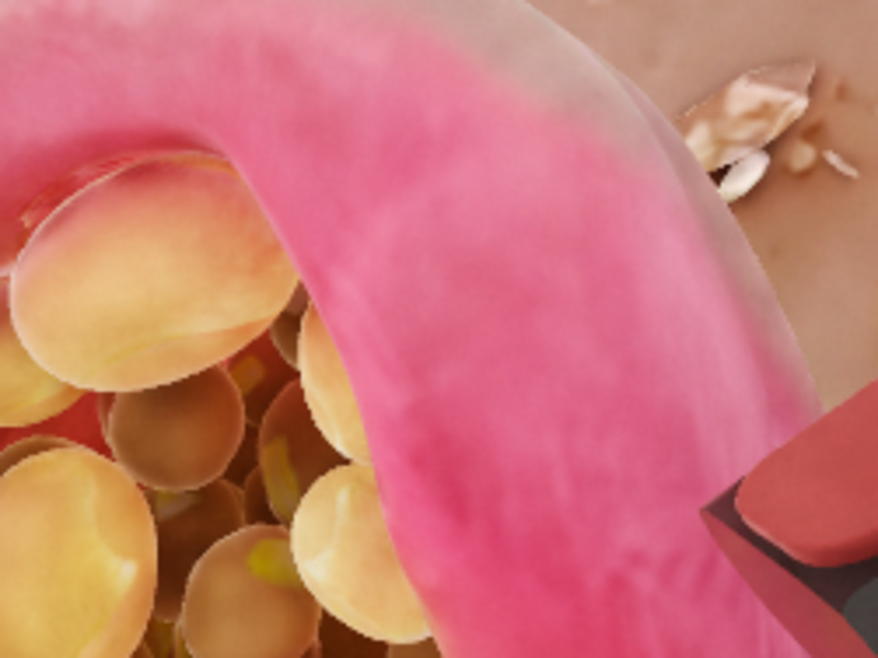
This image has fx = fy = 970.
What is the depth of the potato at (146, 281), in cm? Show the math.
Real size ≈ 5.9 cm
Edge pixels: (97, 182), (193, 374)
Size in the image = √((193 - 97)² + (374 - 182)²) = 215 px
Distance from the camera = focal length × real size / size in the image = 970 × 5.9 / 215 = 26.6 cm
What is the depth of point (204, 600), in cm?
27.7
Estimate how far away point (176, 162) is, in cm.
26.2
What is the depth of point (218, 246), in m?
0.25
